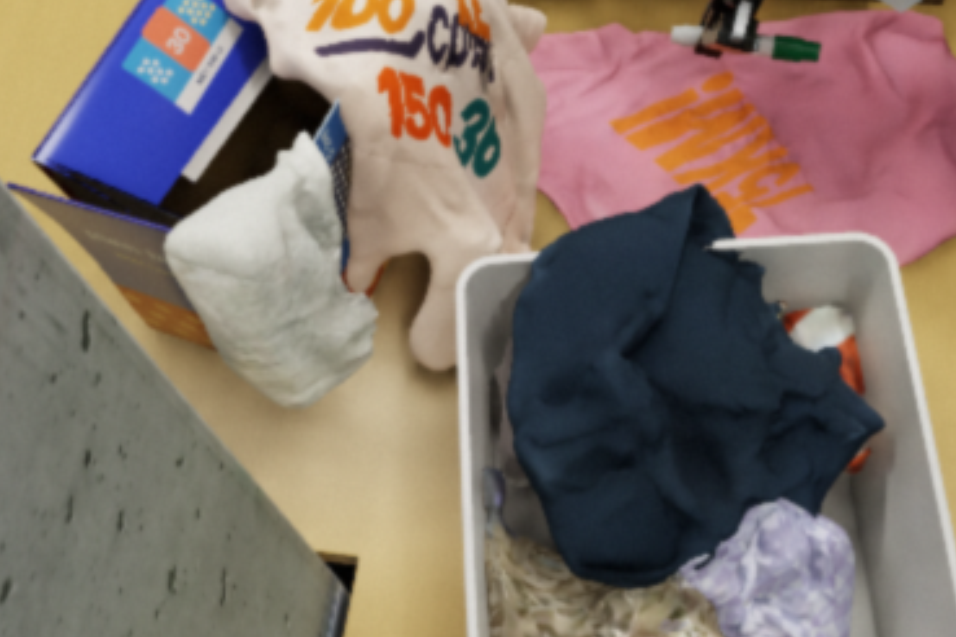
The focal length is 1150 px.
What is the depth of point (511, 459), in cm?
80.2
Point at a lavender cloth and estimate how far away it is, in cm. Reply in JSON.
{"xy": [804, 568], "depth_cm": 72.6}
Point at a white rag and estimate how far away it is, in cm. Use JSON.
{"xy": [224, 265], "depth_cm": 69.0}
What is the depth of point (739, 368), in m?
0.726
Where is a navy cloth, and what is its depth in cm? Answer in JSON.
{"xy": [625, 306], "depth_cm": 73.1}
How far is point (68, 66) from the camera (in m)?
1.038
